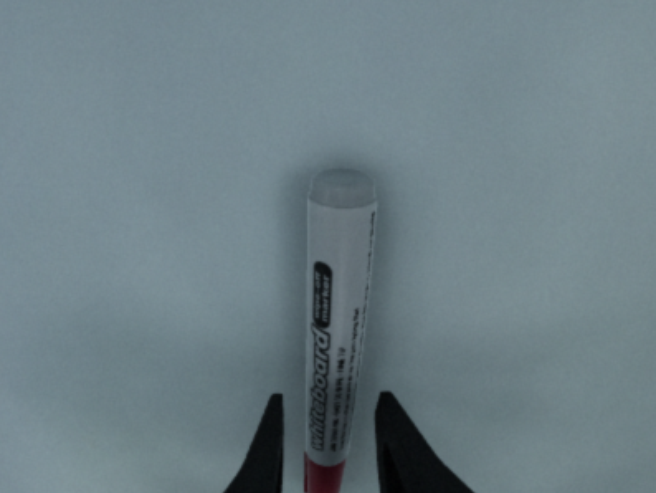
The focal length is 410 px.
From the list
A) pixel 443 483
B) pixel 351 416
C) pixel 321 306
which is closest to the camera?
pixel 443 483

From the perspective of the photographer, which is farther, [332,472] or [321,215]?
[332,472]

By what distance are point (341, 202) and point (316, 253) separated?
15 millimetres

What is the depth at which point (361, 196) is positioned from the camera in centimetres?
8.8

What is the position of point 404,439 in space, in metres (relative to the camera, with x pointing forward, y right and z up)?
(0.092, 0.020, -0.048)

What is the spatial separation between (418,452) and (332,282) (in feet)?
0.15

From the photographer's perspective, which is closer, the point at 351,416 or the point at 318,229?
the point at 318,229

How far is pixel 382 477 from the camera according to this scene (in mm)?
106

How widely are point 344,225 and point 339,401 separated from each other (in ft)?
0.19

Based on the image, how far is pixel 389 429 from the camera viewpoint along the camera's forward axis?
0.10 meters

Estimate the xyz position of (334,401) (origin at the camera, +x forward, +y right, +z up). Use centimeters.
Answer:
(11.5, 0.2, -4.6)

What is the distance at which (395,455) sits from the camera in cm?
9.5

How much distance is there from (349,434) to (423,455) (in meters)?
0.05

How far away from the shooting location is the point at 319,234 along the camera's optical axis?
92 mm

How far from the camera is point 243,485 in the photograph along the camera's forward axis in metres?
0.07

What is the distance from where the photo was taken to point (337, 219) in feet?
0.29

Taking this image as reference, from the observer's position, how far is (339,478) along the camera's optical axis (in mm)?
143
